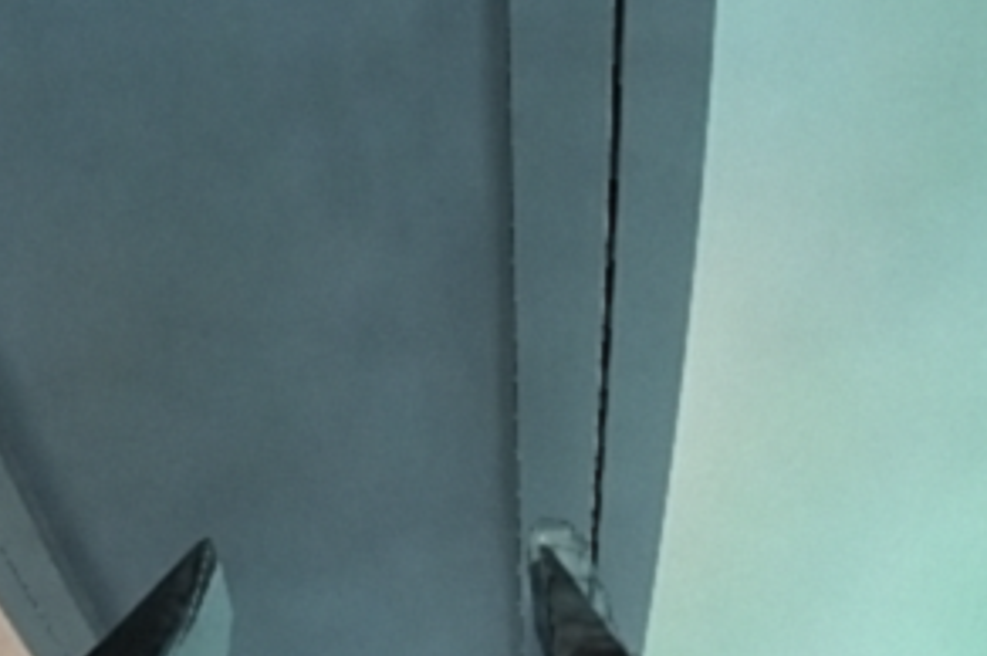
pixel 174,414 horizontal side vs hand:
left
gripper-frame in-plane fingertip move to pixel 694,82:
74 mm to the right, 29 mm up
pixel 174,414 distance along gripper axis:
169 mm
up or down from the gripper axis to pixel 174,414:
down
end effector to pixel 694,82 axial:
143 mm
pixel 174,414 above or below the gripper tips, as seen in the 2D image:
above
